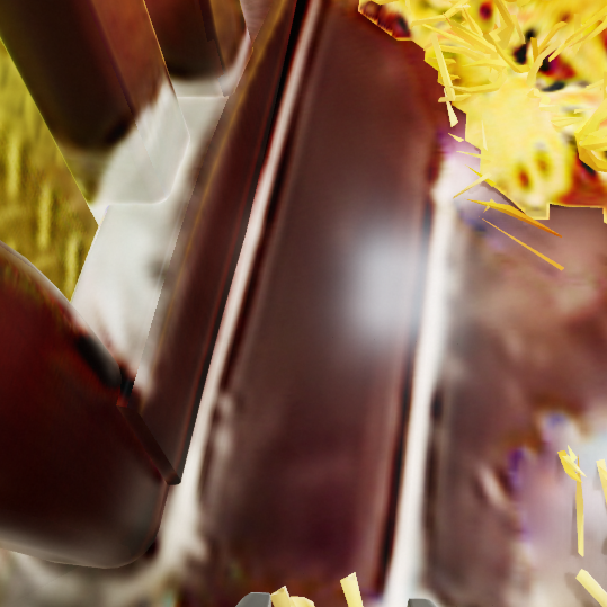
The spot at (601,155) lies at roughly 200 mm from the camera.
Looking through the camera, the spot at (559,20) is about 212 mm away.
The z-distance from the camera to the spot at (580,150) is 198 mm.
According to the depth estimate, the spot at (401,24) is 235 mm from the camera.
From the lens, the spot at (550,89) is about 214 mm away.
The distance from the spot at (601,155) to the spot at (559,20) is 37 mm.
